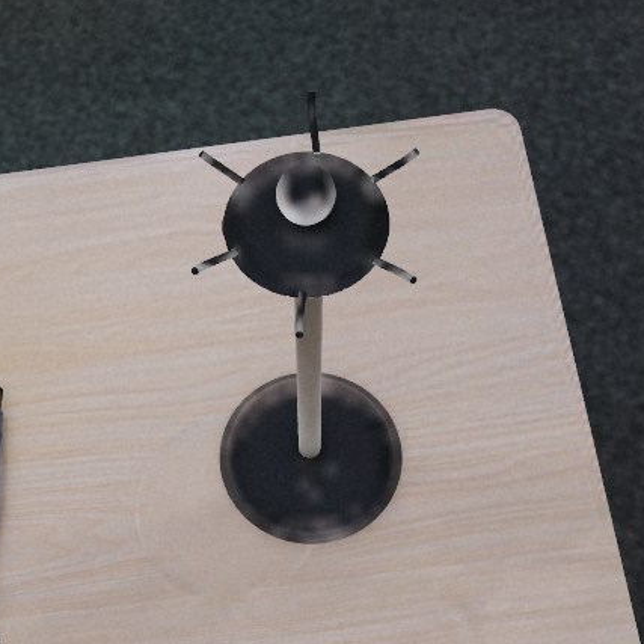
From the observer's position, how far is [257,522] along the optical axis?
42.60 inches

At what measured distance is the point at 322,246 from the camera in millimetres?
738

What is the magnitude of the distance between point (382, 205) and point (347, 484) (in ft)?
1.239

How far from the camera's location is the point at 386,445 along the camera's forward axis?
1107 mm

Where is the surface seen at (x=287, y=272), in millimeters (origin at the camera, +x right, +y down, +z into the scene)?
(-19, -27, 736)

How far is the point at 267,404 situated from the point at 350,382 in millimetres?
73

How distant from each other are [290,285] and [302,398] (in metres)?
0.249

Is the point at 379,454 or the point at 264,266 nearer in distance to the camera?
the point at 264,266

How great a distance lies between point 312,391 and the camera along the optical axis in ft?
3.144

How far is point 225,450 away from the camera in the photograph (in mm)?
1106

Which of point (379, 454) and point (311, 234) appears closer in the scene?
point (311, 234)

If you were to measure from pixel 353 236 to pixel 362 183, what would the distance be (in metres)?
0.036

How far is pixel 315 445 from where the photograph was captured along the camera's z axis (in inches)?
41.98

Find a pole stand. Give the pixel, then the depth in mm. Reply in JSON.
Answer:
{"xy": [326, 207], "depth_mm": 719}

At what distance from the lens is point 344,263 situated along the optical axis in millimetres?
738

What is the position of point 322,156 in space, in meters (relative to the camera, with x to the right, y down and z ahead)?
(-0.001, -0.093, 0.771)

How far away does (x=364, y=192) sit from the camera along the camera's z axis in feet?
2.482

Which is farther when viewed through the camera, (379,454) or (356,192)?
(379,454)
